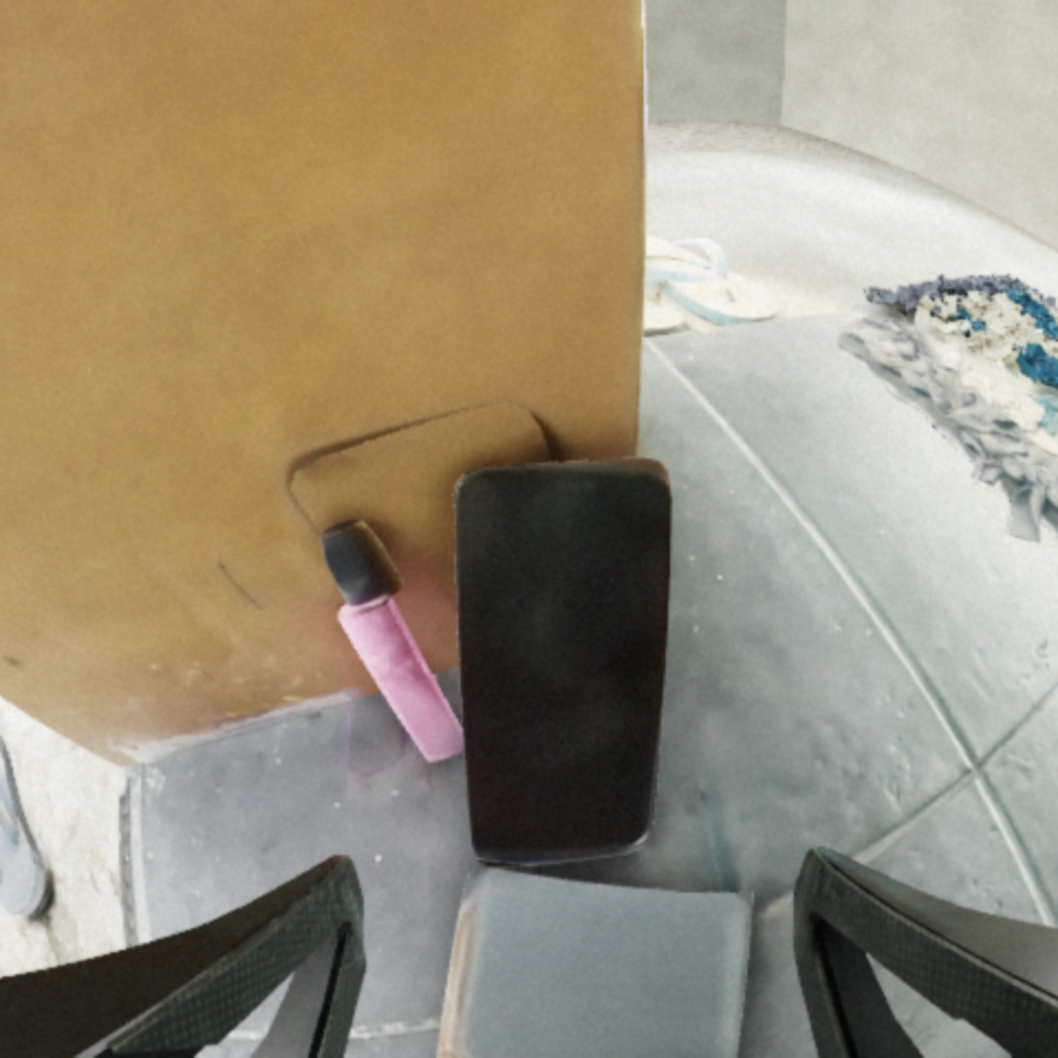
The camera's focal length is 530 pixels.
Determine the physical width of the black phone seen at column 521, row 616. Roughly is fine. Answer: 0.07 meters
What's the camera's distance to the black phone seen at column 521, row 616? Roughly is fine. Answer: 0.16 meters
